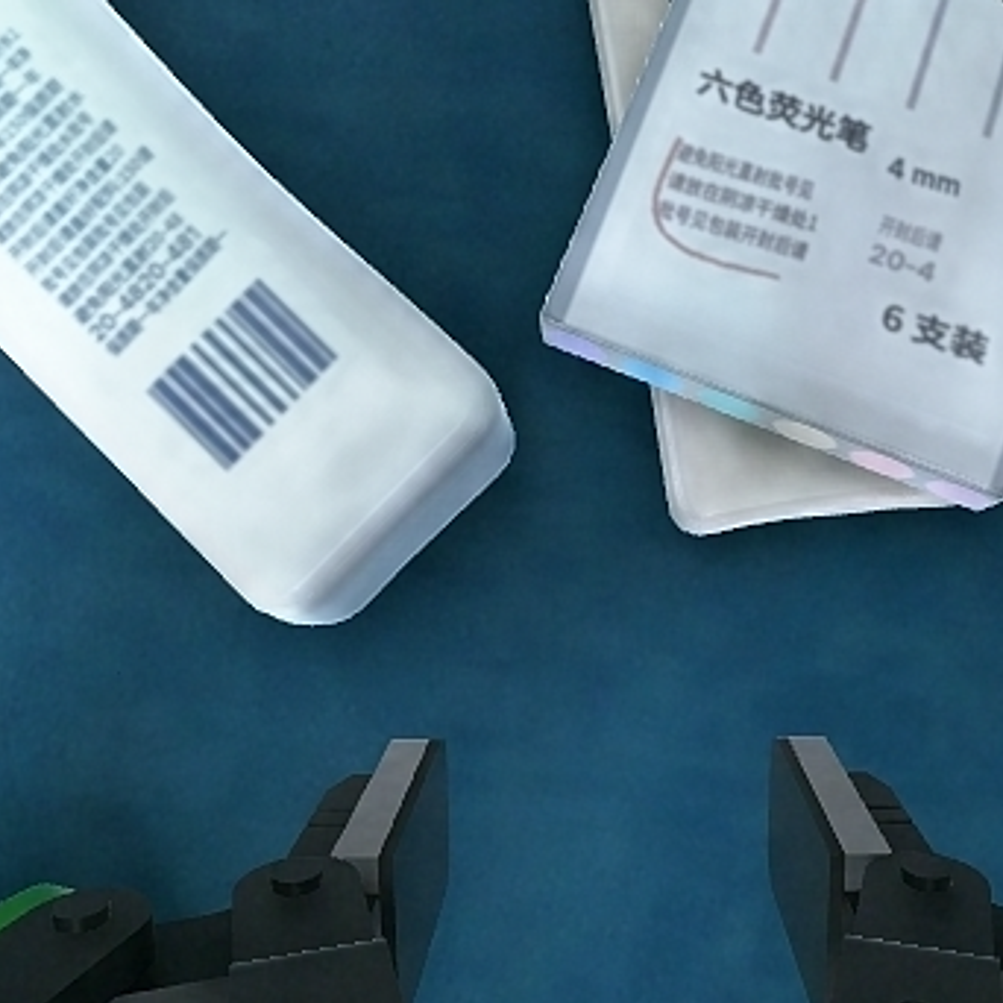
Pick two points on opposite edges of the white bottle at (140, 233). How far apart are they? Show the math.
Physical span ≈ 5.7 cm
Endpoints: (14, 360), (234, 141)
Span in the image = √((234 - 14)² + (360 - 141)²) = 310 px
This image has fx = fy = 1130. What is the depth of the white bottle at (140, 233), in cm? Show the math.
Depth = focal length · physical span / span in the image = 1130 · 5.7 / 310 = 20.8 cm
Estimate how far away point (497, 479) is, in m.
0.247
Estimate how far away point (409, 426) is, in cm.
20.5
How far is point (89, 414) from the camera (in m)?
0.205
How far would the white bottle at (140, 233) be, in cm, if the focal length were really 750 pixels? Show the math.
Depth = focal length · physical span / span in the image = 750 · 5.7 / 310 = 13.8 cm
